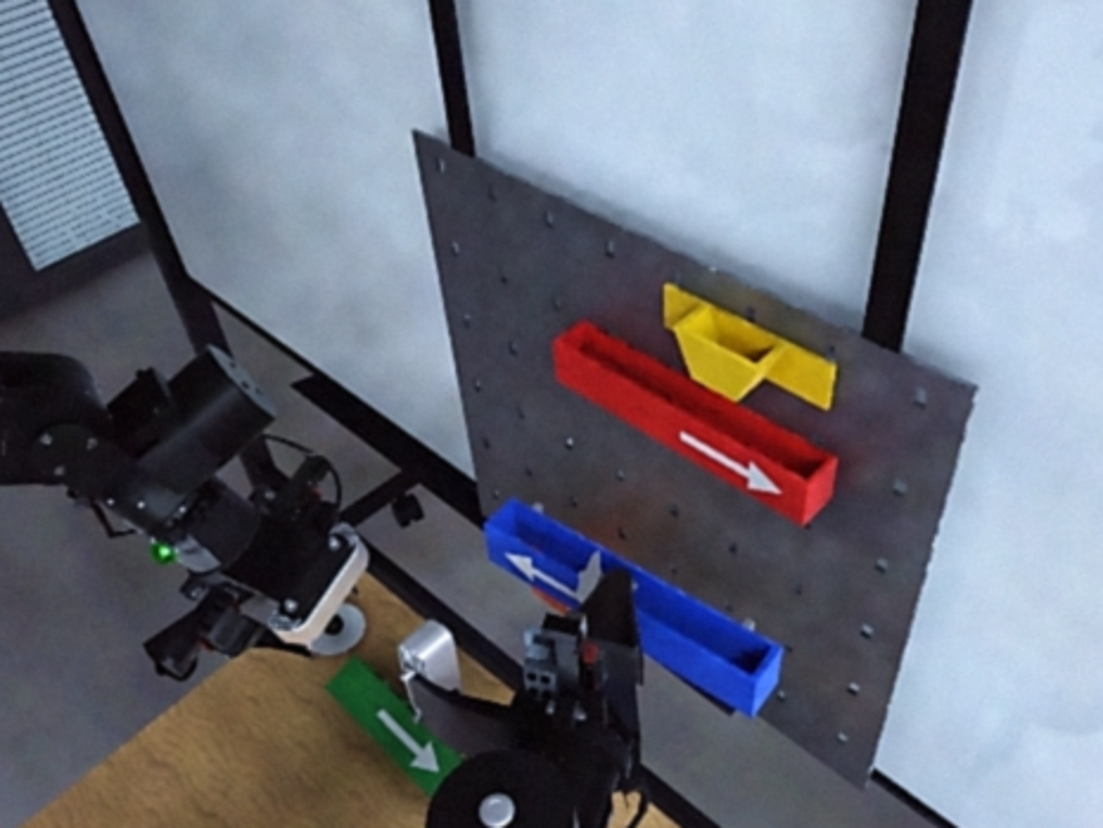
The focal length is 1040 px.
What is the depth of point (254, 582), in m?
0.641
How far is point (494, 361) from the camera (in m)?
0.781
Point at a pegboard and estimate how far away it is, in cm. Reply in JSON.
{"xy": [594, 288], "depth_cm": 64.0}
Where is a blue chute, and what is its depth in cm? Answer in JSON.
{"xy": [753, 674], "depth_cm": 54.4}
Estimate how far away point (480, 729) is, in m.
0.537
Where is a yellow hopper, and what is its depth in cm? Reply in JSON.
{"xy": [712, 357], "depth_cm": 54.7}
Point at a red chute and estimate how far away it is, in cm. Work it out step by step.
Position in the image: (613, 364)
Edges: (559, 334), (832, 495)
Span in pixels = √((832 − 559)² + (495 − 334)²) = 317 px
Physical span ≈ 19.6 cm
Depth = focal length × physical span / span in pixels = 1040 × 19.6 / 317 = 64.3 cm
